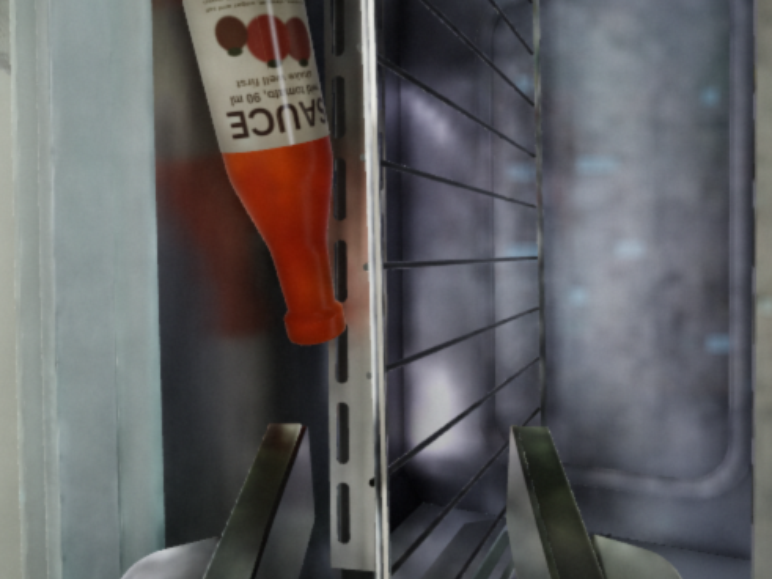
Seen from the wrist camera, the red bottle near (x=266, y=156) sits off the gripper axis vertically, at five centimetres up.
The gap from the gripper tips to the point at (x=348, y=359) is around eight centimetres.
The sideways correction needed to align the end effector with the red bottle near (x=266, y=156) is four centimetres to the left.
